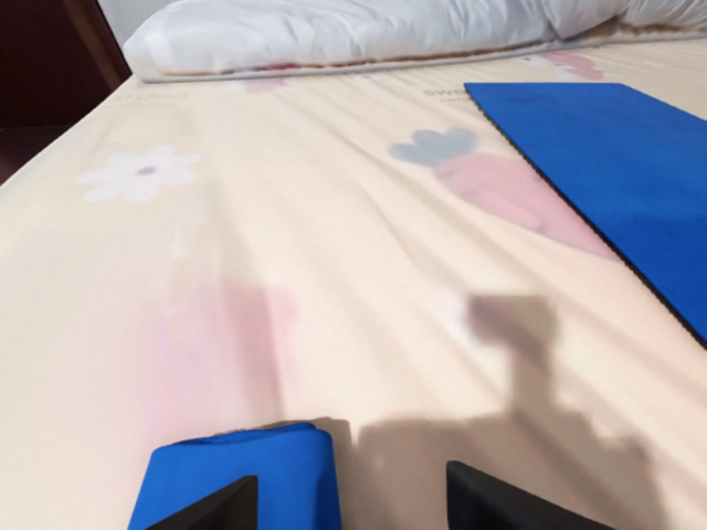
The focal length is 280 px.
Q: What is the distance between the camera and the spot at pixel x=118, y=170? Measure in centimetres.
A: 26.9 centimetres
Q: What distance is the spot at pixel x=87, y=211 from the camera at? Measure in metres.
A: 0.227 metres
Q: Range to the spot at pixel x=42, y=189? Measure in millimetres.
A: 246 millimetres
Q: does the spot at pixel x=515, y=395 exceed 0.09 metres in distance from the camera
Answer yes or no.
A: Yes
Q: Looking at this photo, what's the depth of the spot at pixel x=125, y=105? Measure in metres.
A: 0.384 metres
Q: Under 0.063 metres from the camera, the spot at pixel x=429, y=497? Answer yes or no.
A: No
